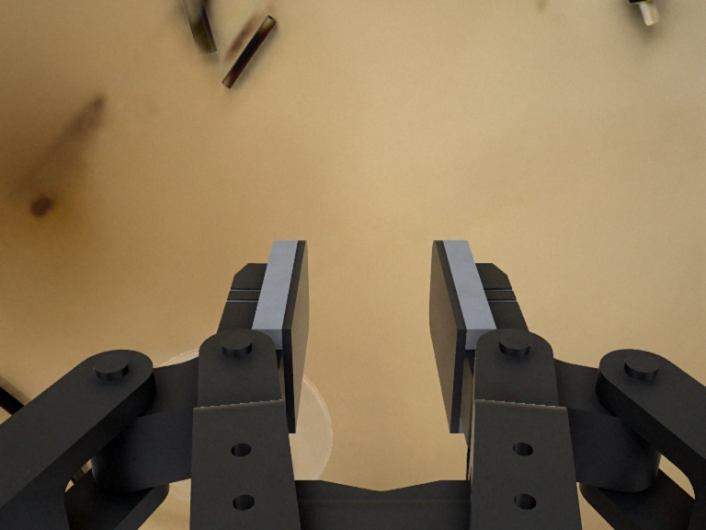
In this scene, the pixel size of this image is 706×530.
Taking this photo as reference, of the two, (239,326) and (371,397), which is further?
(371,397)

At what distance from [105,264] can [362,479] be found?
16.0 centimetres

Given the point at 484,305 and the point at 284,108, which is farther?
the point at 284,108

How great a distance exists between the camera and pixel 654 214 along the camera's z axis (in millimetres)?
330

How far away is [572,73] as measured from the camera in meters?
0.303

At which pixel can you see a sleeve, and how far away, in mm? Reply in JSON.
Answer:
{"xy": [200, 40], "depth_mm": 291}

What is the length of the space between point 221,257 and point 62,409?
22.5 cm

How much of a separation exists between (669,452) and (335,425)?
277 mm

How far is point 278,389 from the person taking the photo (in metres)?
0.119

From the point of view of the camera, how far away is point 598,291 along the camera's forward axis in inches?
13.64

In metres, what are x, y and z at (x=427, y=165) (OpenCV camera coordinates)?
(0.029, -0.039, 0.320)

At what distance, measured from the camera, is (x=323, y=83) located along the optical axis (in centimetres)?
30.5

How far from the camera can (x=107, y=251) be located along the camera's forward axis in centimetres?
33.7

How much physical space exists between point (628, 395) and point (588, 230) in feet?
0.737

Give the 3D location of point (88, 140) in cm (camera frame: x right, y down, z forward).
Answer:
(-10.2, -4.8, 31.5)

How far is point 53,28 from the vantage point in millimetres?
295

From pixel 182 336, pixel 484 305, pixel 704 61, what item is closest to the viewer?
pixel 484 305

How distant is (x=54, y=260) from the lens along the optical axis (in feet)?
1.112
